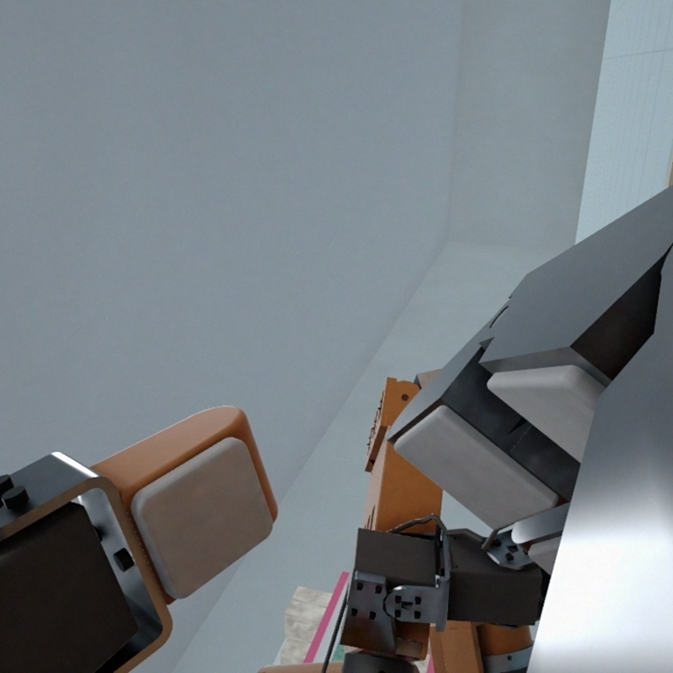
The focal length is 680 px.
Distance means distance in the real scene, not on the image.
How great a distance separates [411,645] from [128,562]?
0.896 ft

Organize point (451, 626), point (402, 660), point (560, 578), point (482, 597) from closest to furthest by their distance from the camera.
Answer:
point (560, 578) < point (482, 597) < point (402, 660) < point (451, 626)

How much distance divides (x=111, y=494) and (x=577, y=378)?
0.082 m

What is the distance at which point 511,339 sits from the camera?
0.300 feet

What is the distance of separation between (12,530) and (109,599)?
0.88 inches

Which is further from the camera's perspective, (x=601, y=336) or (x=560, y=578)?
(x=601, y=336)

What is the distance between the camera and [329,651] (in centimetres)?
39.5

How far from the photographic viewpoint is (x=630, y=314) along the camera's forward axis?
0.062 meters

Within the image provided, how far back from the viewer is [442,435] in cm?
12.1

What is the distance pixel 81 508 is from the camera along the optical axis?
4.48 inches

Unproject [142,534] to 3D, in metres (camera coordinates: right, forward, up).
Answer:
(-0.034, 0.119, -0.035)

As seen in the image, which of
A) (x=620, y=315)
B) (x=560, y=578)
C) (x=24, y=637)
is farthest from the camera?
(x=24, y=637)

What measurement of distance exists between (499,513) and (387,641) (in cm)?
24.2

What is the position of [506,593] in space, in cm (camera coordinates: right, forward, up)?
(8.1, 32.5, -12.3)

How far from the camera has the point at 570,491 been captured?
0.117 m

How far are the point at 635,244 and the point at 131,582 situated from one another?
4.19 inches

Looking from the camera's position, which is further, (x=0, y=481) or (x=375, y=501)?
(x=375, y=501)

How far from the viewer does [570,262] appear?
0.093 metres

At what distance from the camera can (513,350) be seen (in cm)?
8.5

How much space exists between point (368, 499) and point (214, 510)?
362 millimetres

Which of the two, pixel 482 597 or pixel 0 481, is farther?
pixel 482 597

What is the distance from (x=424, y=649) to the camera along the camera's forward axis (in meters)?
0.349

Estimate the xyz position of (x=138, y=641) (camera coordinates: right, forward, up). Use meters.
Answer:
(-0.036, 0.124, -0.056)
